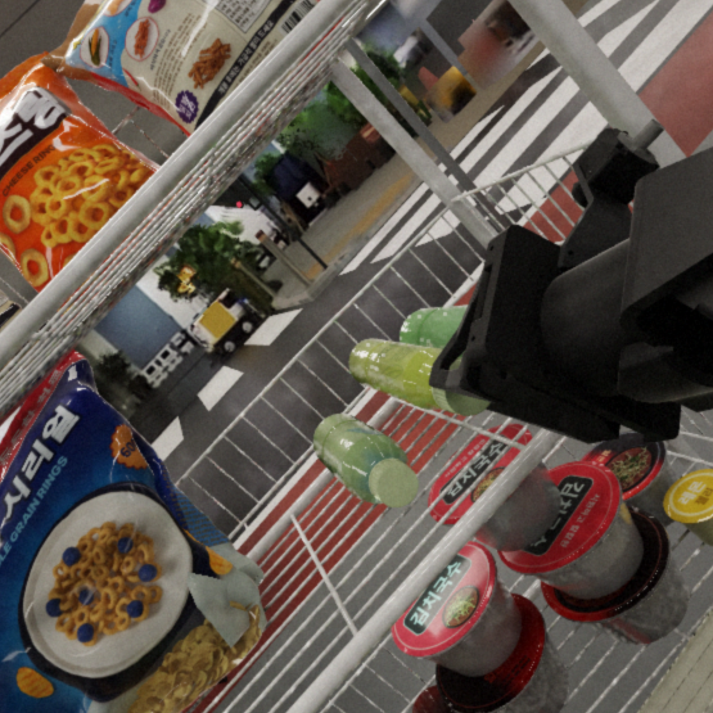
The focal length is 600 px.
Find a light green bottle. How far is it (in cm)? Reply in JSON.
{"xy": [406, 374], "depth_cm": 37.8}
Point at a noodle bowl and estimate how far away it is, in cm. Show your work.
Location: (595, 520)
Edge pixels: (551, 585), (618, 480)
Apparent span = sqrt((618 - 551)**2 + (585 - 480)**2) = 125 px
Physical span ~ 10.4 cm
Depth = focal length * physical span / apparent span = 600 * 10.4 / 125 = 49.9 cm
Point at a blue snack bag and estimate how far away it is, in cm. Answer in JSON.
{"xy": [95, 578], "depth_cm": 44.8}
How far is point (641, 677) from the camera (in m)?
0.898
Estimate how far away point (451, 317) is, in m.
0.481
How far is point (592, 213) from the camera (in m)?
0.272
